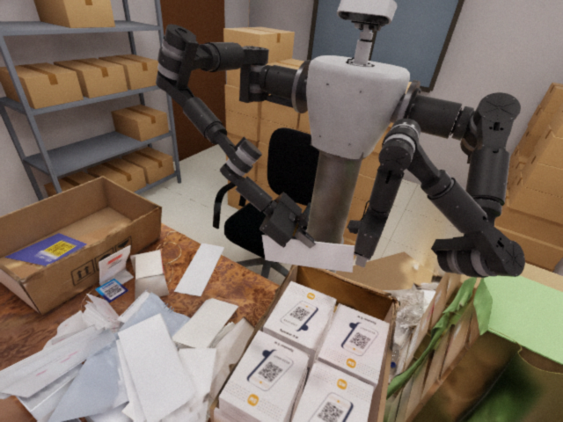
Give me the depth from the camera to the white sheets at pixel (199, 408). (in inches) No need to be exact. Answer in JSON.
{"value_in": 26}
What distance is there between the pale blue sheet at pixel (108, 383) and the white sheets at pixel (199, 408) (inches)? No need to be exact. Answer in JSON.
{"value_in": 8}
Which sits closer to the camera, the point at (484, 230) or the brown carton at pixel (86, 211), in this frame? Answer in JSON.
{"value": "point at (484, 230)"}
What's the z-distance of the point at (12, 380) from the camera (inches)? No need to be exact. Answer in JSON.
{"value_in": 26}
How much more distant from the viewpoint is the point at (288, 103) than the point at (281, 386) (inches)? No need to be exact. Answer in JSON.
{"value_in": 20}
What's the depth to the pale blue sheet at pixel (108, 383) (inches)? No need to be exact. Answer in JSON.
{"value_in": 27}
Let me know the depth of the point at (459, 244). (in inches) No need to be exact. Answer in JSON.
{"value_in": 27}
